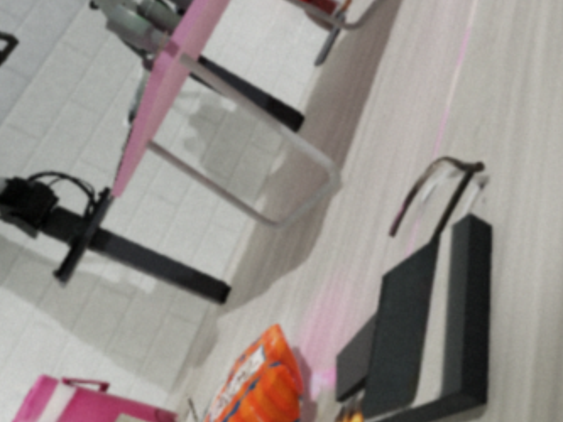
farther from lens, the spot at pixel (433, 368) or the spot at pixel (394, 319)	the spot at pixel (394, 319)
further back: the spot at pixel (227, 419) or the spot at pixel (431, 382)	the spot at pixel (227, 419)
depth of the black rectangular box seen at (442, 302)	36.6 centimetres
lens-to-spot at pixel (359, 405) distance	42.6 centimetres
measured depth of the spot at pixel (202, 0)	71.0 centimetres
Distance (the spot at pixel (404, 289), the black rectangular box seen at (442, 302))	6.0 centimetres
